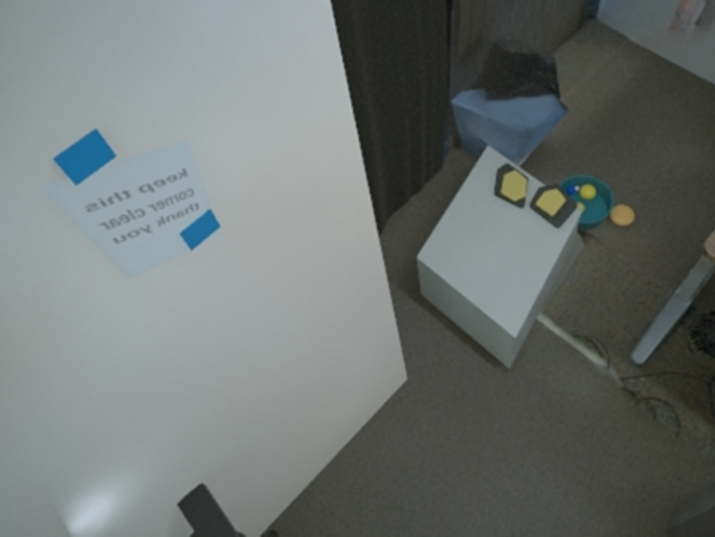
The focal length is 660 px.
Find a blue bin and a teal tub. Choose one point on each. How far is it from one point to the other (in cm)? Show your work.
Blue bin: at (517, 99), depth ≈ 256.0 cm
Teal tub: at (593, 208), depth ≈ 274.6 cm
Gap in the image plane ≈ 52.6 cm
Depth gap = 274.6 - 256.0 = 18.6 cm
Distance = sqrt(gap in the image plane^2 + depth gap^2) = sqrt(52.6^2 + 18.6^2) = 55.8 cm
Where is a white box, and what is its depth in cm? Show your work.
Location: (495, 224)
Opposite edges: (456, 324), (537, 179)
Apparent size = sqrt((537 - 456)^2 + (324 - 179)^2) = 166 px
True size ≈ 61.7 cm
Distance from the camera = focal length * true size / apparent size = 660 * 61.7 / 166 = 245.3 cm
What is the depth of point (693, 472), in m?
2.230
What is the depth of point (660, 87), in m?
3.062
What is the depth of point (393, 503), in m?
2.205
